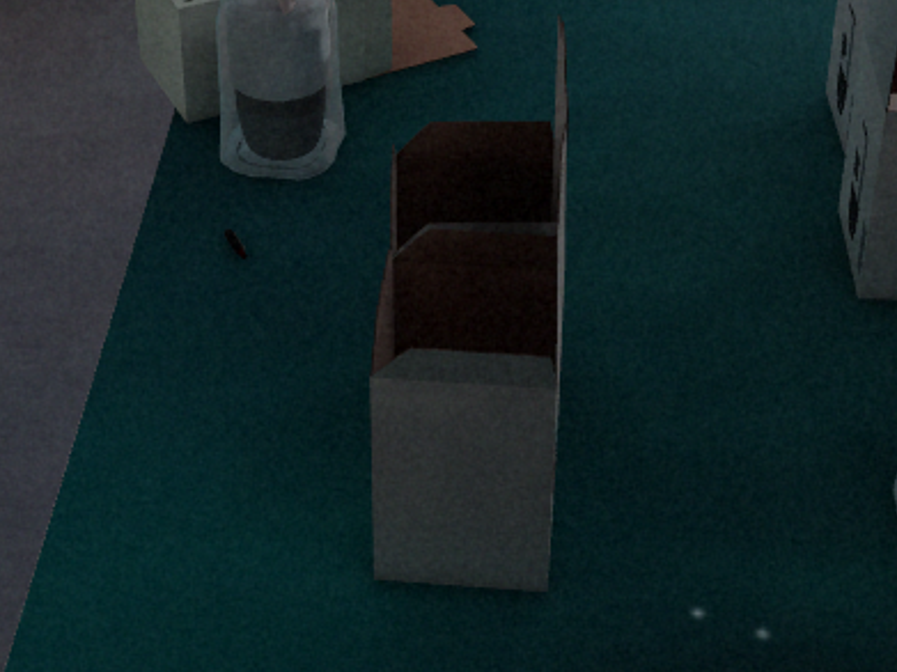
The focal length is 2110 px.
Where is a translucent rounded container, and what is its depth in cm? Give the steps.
Position in the image: (281, 124)
Edge pixels: (216, 22), (337, 17)
Size in pixels = √((337 - 216)² + (22 - 17)²) = 121 px
Actual size ≈ 13.1 cm
Depth = focal length · actual size / size in pixels = 2110 · 13.1 / 121 = 228.4 cm
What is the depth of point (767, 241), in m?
2.271
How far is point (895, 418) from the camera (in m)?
2.031
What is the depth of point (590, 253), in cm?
225.0
